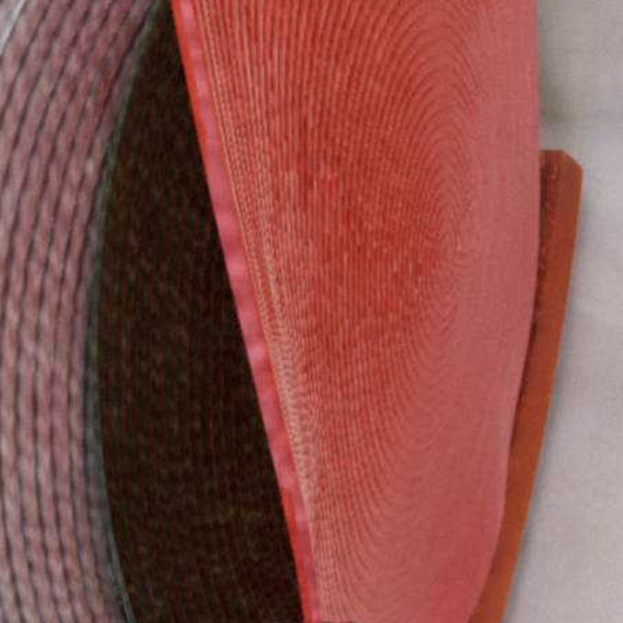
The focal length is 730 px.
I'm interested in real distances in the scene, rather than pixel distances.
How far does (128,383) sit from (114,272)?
0.020 metres

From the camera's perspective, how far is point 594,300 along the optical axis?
0.498 meters

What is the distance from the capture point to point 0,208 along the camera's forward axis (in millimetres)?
104

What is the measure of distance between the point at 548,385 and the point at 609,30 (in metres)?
0.254

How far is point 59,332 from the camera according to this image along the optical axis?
0.388 feet

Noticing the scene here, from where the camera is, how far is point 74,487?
123 mm

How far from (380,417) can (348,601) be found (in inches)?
2.04

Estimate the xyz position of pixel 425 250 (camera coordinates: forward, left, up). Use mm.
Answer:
(224, -35, 19)

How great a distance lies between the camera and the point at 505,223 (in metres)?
0.336

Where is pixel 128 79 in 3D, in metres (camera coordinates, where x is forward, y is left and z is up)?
(0.125, 0.033, 0.042)

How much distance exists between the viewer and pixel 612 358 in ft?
1.558

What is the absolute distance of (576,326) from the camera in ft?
1.626

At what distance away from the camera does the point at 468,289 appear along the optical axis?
28.1 cm

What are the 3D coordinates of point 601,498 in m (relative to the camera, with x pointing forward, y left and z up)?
(0.437, -0.187, -0.122)

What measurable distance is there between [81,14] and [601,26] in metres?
0.451

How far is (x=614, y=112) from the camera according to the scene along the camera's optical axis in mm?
538

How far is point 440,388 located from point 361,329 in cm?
9.3
